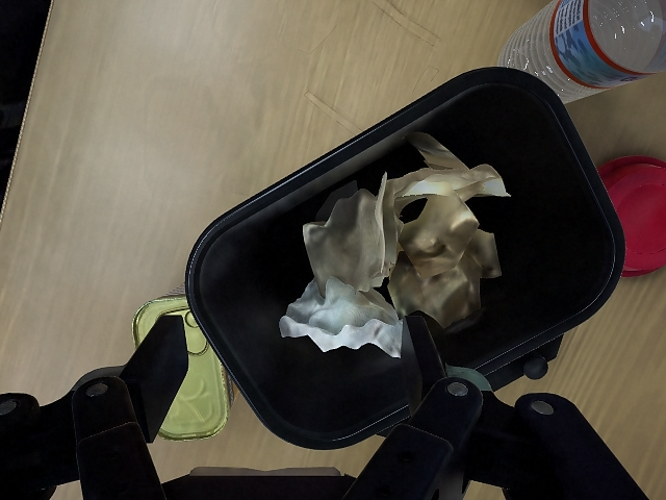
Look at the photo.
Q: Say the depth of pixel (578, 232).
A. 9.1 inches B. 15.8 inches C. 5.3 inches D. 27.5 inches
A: A
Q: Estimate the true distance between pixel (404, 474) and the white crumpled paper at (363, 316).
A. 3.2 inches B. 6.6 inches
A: B
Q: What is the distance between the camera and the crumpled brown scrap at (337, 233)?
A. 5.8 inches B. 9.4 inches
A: B
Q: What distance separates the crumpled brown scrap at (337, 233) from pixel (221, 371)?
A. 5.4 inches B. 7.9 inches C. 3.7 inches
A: A
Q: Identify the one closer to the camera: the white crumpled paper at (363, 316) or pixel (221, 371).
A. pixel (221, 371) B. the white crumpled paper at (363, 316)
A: B
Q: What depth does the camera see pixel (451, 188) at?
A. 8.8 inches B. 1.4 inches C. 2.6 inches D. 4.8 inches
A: A
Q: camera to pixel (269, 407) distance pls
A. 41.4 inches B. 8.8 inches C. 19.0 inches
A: B
